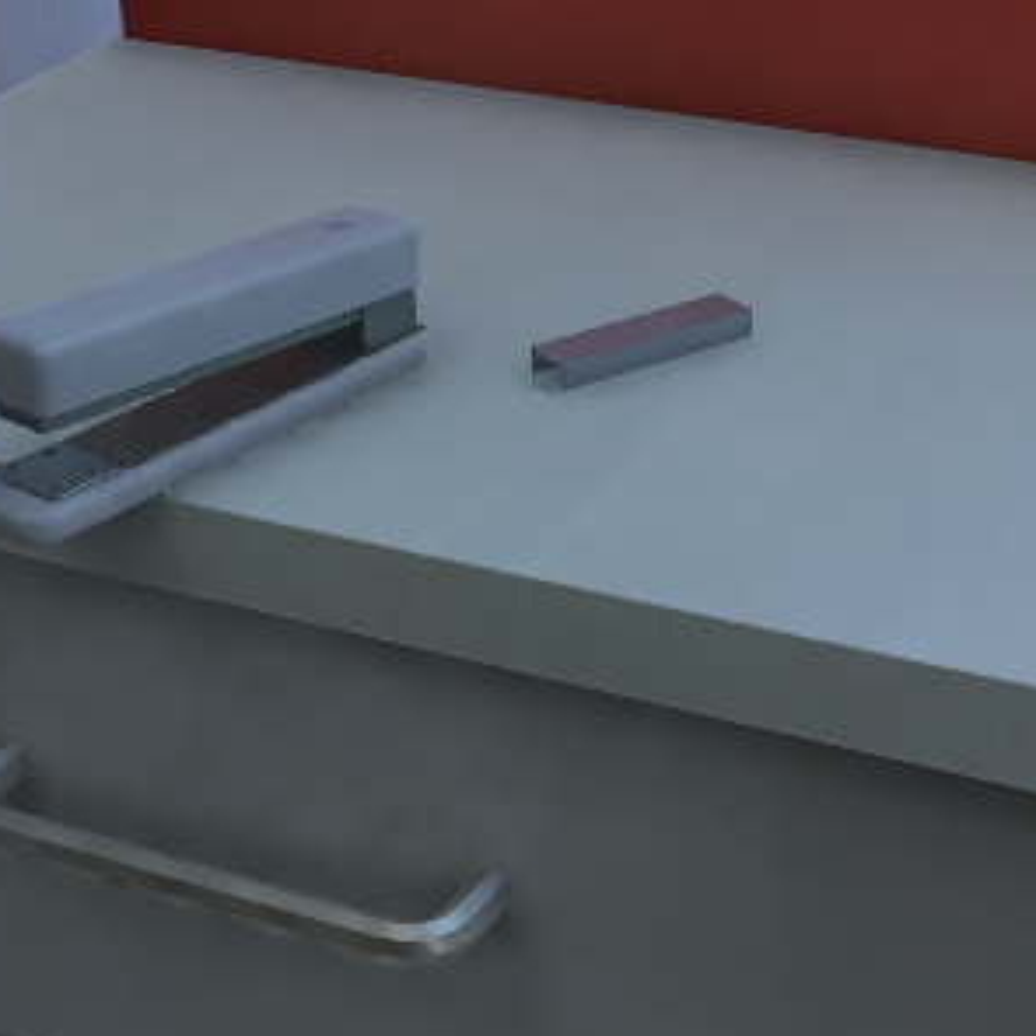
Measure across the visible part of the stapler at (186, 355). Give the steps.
Physical span ≈ 4.2 cm
Opposite edges: (158, 266), (220, 461)
Span in the image = √((220 − 158)² + (461 − 266)²) = 205 px
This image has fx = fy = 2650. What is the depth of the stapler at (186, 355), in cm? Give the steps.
Depth = focal length × physical span ÷ span in the image = 2650 × 4.2 ÷ 205 = 54.3 cm
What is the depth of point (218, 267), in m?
0.553
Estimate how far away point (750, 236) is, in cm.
65.7
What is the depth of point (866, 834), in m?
0.514
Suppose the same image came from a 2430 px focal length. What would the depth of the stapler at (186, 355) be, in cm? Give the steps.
Depth = focal length × physical span ÷ span in the image = 2430 × 4.2 ÷ 205 = 49.8 cm
